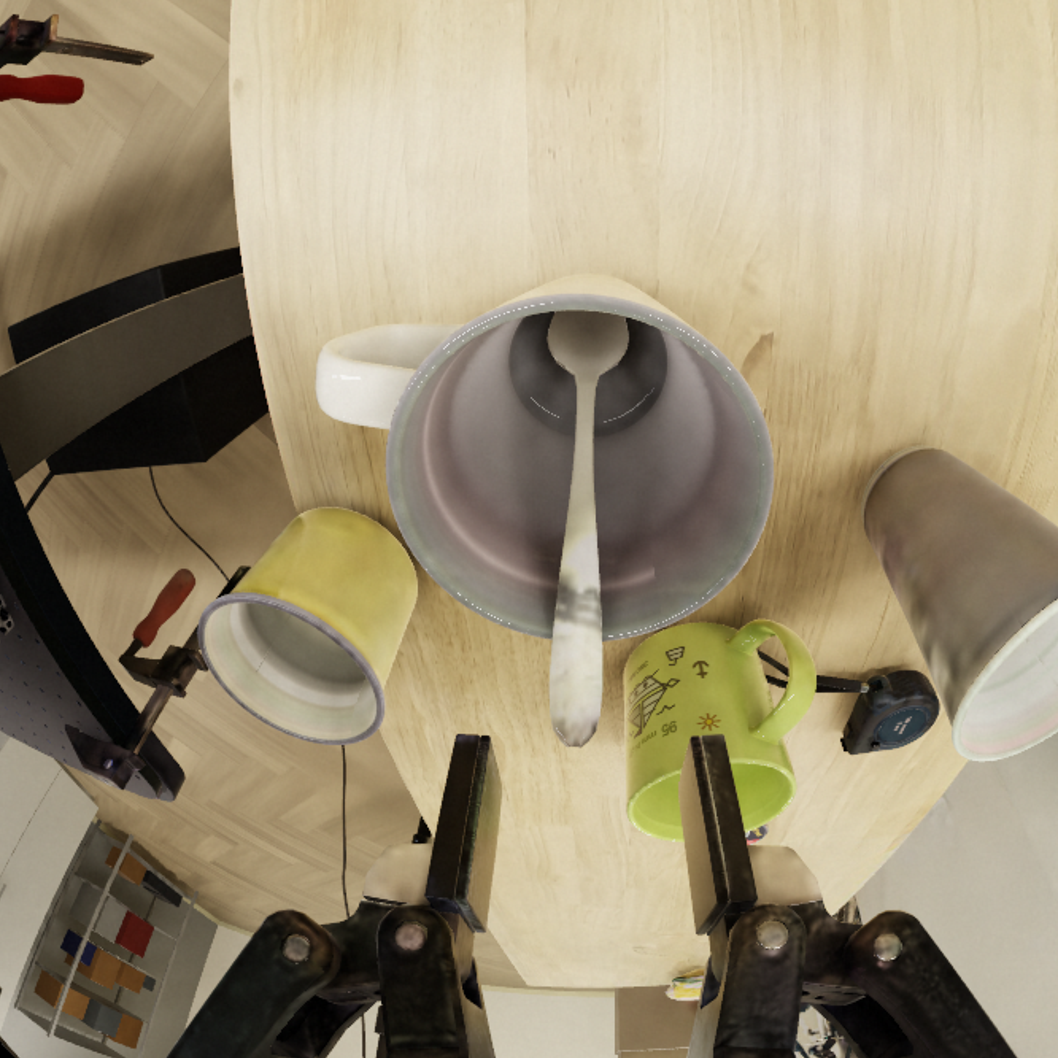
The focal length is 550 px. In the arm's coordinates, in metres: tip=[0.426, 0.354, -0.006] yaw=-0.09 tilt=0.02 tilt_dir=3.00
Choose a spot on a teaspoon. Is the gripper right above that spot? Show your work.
Teaspoon: at (582, 347)
Spot straight below the gripper: (592, 687)
Error right in the picture ≈ -0.005 m
Error up in the picture ≈ 0.055 m
Picture right, in the arm's axes = (cos(yaw), sin(yaw)) = (cos(-0.09), sin(-0.09)) = (0.996, -0.090)
Picture up, in the arm's axes = (-sin(yaw), cos(yaw)) = (0.090, 0.996)
Move = error right × picture right + error up × picture up = -0.005 × (0.996, -0.090) + 0.055 × (0.090, 0.996) = (0.000, 0.055) m
Goal = tip + move = (0.426, 0.354) + (0.000, 0.055) = (0.426, 0.409) m
Distance to move = √(0.000² + 0.055²) = 0.055 m
Lined up (within 0.02 m)? 0.055 ≥ 0.02, so no
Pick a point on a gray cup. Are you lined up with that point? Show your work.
Gray cup: at (1003, 634)
Spot straight below the gripper: (592, 687)
Error right in the picture ≈ 0.129 m
Error up in the picture ≈ -0.002 m
Picture right, in the arm's axes = (cos(yaw), sin(yaw)) = (cos(-0.09), sin(-0.09)) = (0.996, -0.090)
Picture up, in the arm's axes = (-sin(yaw), cos(yaw)) = (0.090, 0.996)
Move = error right × picture right + error up × picture up = 0.129 × (0.996, -0.090) + (-0.002) × (0.090, 0.996) = (0.128, -0.014) m
Goal = tip + move = (0.426, 0.354) + (0.128, -0.014) = (0.554, 0.340) m
Distance to move = √(0.128² + (-0.014)²) = 0.129 m
Lined up (within 0.02 m)? 0.129 ≥ 0.02, so no
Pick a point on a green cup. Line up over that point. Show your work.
Green cup: at (710, 688)
Spot straight below the gripper: (592, 687)
Error right in the picture ≈ 0.057 m
Error up in the picture ≈ -0.104 m
Picture right, in the arm's axes = (cos(yaw), sin(yaw)) = (cos(-0.09), sin(-0.09)) = (0.996, -0.090)
Picture up, in the arm's axes = (-sin(yaw), cos(yaw)) = (0.090, 0.996)
Move = error right × picture right + error up × picture up = 0.057 × (0.996, -0.090) + (-0.104) × (0.090, 0.996) = (0.047, -0.109) m
Goal = tip + move = (0.426, 0.354) + (0.047, -0.109) = (0.473, 0.245) m
Distance to move = √(0.047² + (-0.109)²) = 0.119 m
Lined up already (within 0.02 m)? 0.119 ≥ 0.02, so no
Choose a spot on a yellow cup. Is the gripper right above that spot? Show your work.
Yellow cup: at (320, 598)
Spot straight below the gripper: (592, 687)
Error right in the picture ≈ -0.114 m
Error up in the picture ≈ -0.035 m, ignoring height (the point only appears above the landing spot because of the viewpoint)
Picture right, in the arm's axes = (cos(yaw), sin(yaw)) = (cos(-0.09), sin(-0.09)) = (0.996, -0.090)
Picture up, in the arm's axes = (-sin(yaw), cos(yaw)) = (0.090, 0.996)
Move = error right × picture right + error up × picture up = -0.114 × (0.996, -0.090) + (-0.035) × (0.090, 0.996) = (-0.117, -0.025) m
Goal = tip + move = (0.426, 0.354) + (-0.117, -0.025) = (0.309, 0.329) m
Distance to move = √((-0.117)² + (-0.025)²) = 0.120 m
Lined up (within 0.02 m)? 0.120 ≥ 0.02, so no
